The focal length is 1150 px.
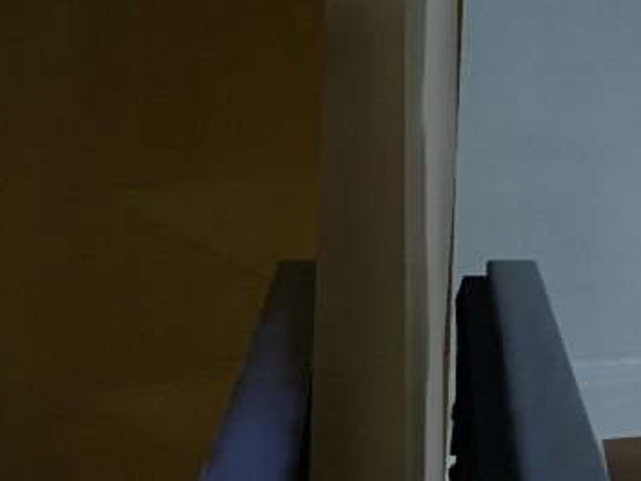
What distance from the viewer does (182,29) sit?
0.19 m

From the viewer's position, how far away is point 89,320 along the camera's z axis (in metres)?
0.16

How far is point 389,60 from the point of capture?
73mm

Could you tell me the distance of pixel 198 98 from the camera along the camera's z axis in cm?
18.1

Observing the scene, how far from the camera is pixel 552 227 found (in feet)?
0.72

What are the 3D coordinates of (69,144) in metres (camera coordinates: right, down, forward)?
(-0.037, -0.014, 0.176)

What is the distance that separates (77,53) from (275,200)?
1.57 inches

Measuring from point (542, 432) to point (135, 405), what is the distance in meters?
0.10

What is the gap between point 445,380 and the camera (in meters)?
0.16

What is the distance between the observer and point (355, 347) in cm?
6.5

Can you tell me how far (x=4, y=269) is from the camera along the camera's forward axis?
0.16 m

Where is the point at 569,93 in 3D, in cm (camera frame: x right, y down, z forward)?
(5.1, -3.0, 23.4)

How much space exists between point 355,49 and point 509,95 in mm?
166

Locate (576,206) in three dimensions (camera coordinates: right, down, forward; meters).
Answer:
(0.051, -0.007, 0.223)

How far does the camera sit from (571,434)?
0.07 m
